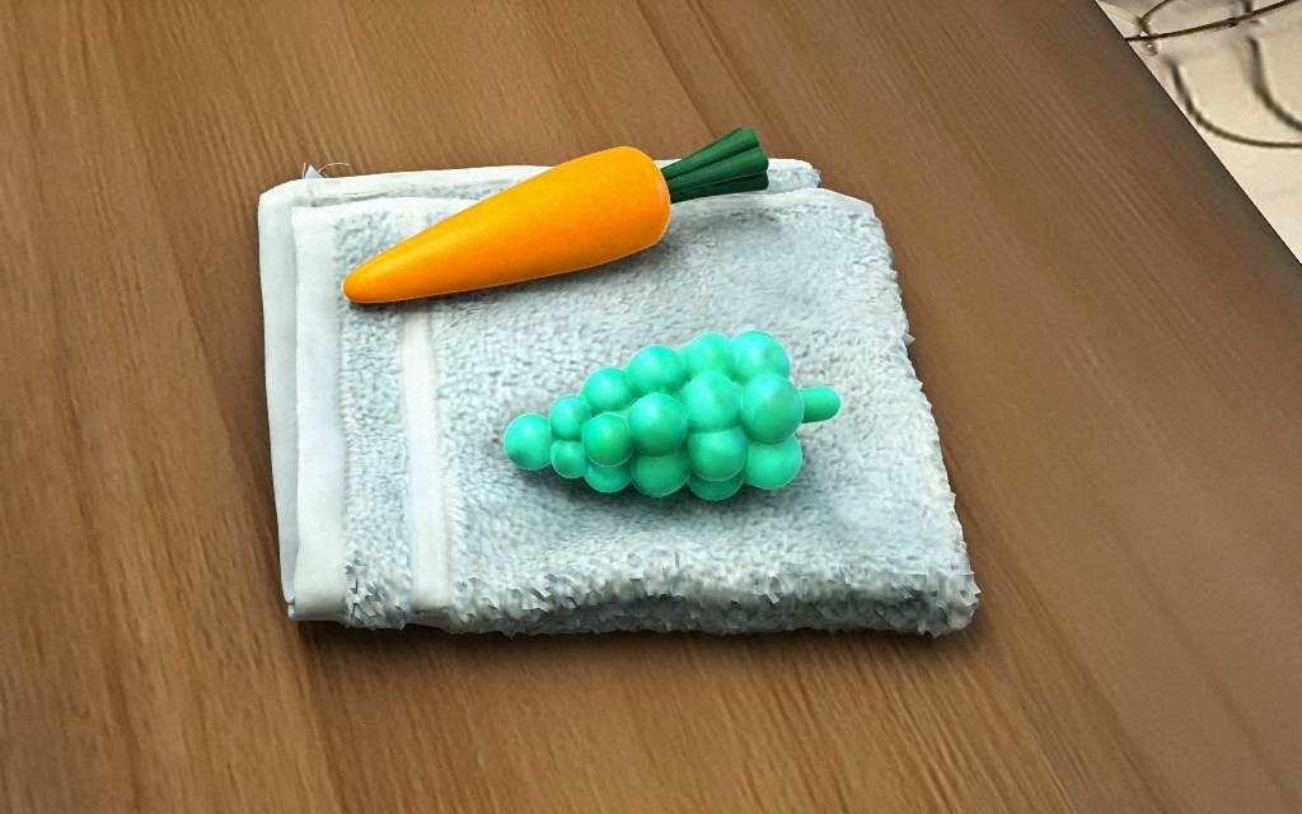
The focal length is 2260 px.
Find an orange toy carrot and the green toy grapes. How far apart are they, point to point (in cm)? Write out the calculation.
Orange toy carrot: at (581, 192), depth ≈ 62.3 cm
Green toy grapes: at (684, 403), depth ≈ 56.1 cm
Gap in the image plane ≈ 6.5 cm
Depth gap = 62.3 − 56.1 = 6.2 cm
Total distance = √(gap in the image plane² + depth gap²) = √(6.5² + 6.2²) = 9.0 cm
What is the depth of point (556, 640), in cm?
57.0
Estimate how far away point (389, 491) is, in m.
0.56
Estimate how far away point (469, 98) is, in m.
0.72
